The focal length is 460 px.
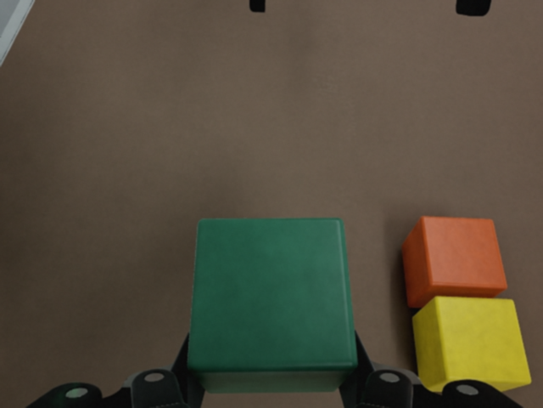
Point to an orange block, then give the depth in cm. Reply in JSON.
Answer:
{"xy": [442, 263], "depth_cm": 29.6}

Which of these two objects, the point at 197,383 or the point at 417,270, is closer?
the point at 197,383

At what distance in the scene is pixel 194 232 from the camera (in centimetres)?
35.7

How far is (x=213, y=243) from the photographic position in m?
0.151

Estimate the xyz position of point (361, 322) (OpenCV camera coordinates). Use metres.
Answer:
(0.063, 0.084, 0.327)

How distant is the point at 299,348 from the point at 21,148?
1.144 feet

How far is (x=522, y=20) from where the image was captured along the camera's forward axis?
48.5 centimetres

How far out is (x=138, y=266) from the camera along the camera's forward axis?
0.343m

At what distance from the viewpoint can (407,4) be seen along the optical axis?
49.2cm

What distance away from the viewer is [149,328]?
32.1cm

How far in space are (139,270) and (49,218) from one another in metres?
0.087

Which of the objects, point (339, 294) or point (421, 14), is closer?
point (339, 294)

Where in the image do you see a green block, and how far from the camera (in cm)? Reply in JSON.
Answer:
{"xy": [251, 284], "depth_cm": 14.4}

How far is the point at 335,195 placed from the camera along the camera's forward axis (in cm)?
37.7

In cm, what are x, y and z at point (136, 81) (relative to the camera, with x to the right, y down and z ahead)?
(-12.6, -11.4, 43.0)

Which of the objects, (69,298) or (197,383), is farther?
(69,298)

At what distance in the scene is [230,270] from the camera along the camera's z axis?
0.146 metres

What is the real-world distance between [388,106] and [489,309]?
0.210m

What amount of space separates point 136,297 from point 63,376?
0.219 feet
